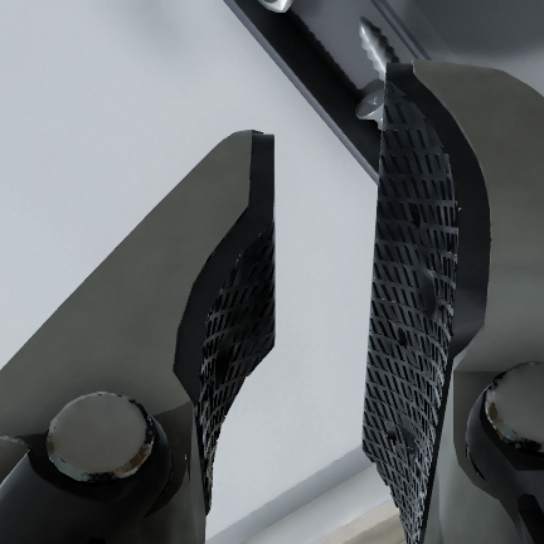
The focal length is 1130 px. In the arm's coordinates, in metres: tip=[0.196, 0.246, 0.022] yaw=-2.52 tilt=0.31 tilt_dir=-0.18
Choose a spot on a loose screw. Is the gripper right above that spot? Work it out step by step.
Loose screw: at (380, 57)
Where the gripper would land: (395, 4)
Gap right in the image ≈ -0.002 m
Gap up in the image ≈ -0.010 m
Image right, in the arm's axes = (cos(yaw), sin(yaw)) = (cos(-2.52), sin(-2.52)) = (-0.813, -0.582)
Image up, in the arm's axes = (-sin(yaw), cos(yaw)) = (0.582, -0.813)
Move = gap right × image right + gap up × image up = -0.002 × (-0.813, -0.582) + (-0.010) × (0.582, -0.813) = (-0.004, 0.009) m
New position = tip + move = (0.196, 0.246) + (-0.004, 0.009) = (0.192, 0.255) m
Distance to move = √((-0.004)² + 0.009²) = 0.010 m
Lined up (within 0.02 m)? 0.010 < 0.02, so yes
